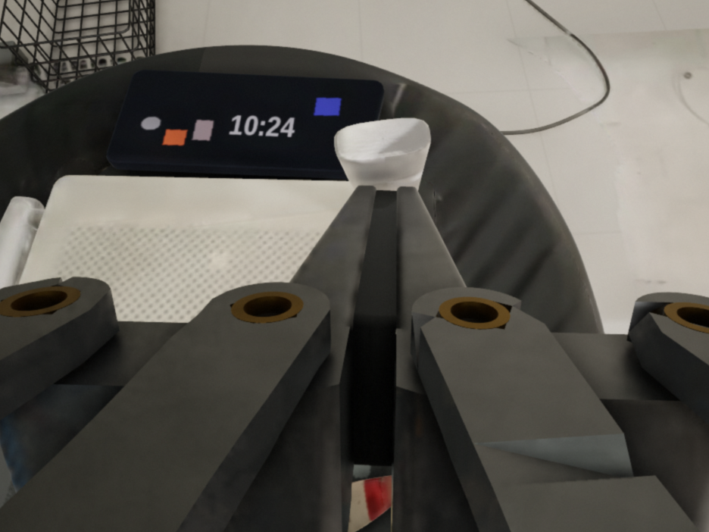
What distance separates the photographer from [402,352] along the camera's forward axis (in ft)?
0.144

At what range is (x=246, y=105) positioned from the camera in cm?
29.2

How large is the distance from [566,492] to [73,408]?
0.122ft

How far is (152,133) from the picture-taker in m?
0.287

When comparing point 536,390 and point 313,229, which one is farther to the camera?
point 313,229

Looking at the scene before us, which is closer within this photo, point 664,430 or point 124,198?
point 664,430

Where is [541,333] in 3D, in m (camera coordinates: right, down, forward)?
(0.015, 0.005, 0.037)

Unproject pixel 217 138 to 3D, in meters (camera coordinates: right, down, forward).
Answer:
(-0.077, -0.072, 0.283)

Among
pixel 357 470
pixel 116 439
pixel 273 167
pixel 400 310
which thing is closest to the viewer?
pixel 116 439

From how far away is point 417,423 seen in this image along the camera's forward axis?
0.039 meters

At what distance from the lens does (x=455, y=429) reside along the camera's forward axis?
0.098 ft

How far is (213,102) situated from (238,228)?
10.0 cm

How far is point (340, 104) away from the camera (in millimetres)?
290

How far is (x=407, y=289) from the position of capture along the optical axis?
0.186 ft

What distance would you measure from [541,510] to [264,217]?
0.226 metres

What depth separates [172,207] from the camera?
24.5cm

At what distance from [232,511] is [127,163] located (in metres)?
0.287
